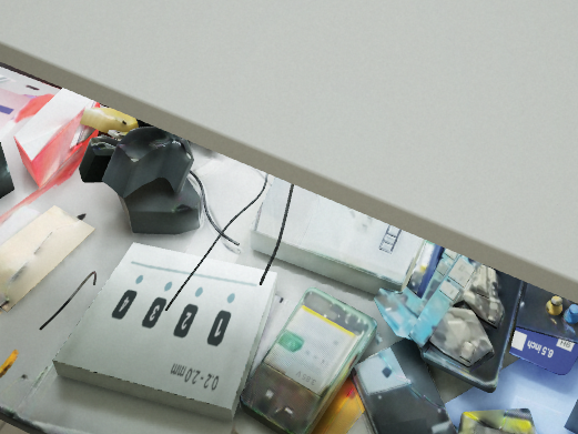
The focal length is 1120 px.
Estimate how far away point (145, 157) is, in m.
1.147
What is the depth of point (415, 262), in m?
1.214
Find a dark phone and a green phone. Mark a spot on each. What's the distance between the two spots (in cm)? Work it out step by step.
Dark phone: at (409, 409), depth ≈ 111.8 cm
Green phone: at (313, 419), depth ≈ 109.8 cm
Difference across the image ≈ 9.6 cm
Depth difference = 111.8 − 109.8 = 2.0 cm
Straight-line distance = √(difference across the image² + depth difference²) = √(9.6² + 2.0²) = 9.8 cm
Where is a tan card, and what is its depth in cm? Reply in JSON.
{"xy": [30, 260], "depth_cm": 120.0}
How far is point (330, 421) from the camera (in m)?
1.114
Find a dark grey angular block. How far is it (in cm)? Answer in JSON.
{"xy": [156, 202], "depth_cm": 120.8}
